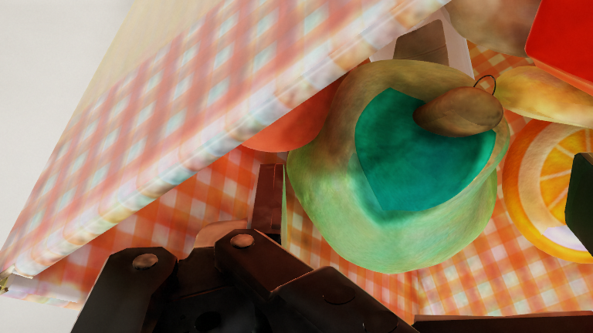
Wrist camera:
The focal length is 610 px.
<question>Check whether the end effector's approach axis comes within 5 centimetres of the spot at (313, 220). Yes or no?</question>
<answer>Yes</answer>
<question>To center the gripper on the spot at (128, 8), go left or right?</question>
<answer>Left</answer>
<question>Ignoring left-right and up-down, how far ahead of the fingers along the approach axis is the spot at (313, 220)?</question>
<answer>About 9 millimetres</answer>
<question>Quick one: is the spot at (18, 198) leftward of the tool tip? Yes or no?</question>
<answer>Yes</answer>
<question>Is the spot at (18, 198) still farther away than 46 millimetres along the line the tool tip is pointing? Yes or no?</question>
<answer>Yes</answer>
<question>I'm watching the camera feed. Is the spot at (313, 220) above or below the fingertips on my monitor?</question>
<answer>Below</answer>
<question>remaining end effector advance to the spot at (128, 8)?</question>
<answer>About 42 millimetres</answer>
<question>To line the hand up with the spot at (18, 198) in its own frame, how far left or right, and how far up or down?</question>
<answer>Left 159 millimetres / down 52 millimetres</answer>
